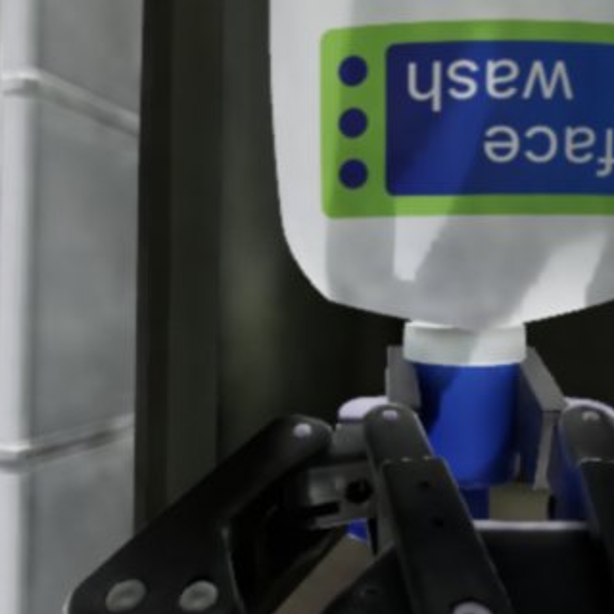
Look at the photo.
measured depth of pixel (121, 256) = 153 millimeters.
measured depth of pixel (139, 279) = 157 millimeters.
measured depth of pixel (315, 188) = 143 millimeters.
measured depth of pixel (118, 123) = 153 millimeters.
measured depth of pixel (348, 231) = 141 millimeters.
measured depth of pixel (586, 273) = 136 millimeters.
